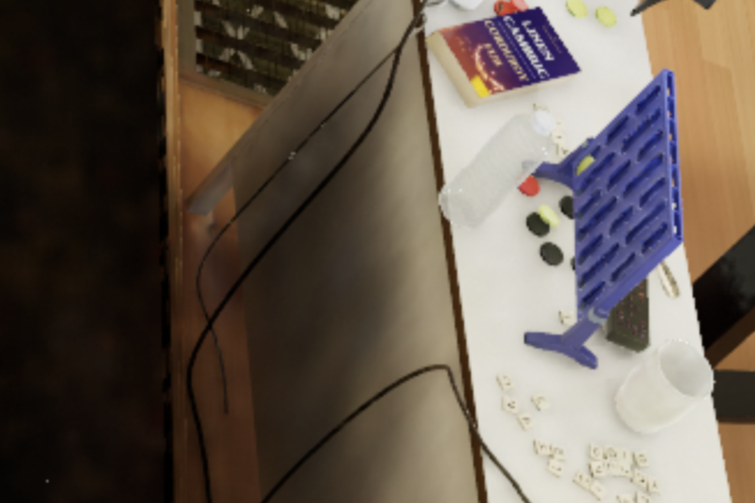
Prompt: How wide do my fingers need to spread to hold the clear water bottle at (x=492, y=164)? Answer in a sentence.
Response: It measures about 6 centimeters.

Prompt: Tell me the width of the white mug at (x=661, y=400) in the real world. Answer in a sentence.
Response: My estimate is 8 centimeters.

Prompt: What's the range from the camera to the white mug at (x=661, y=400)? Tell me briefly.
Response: Roughly 357 centimeters from the viewpoint.

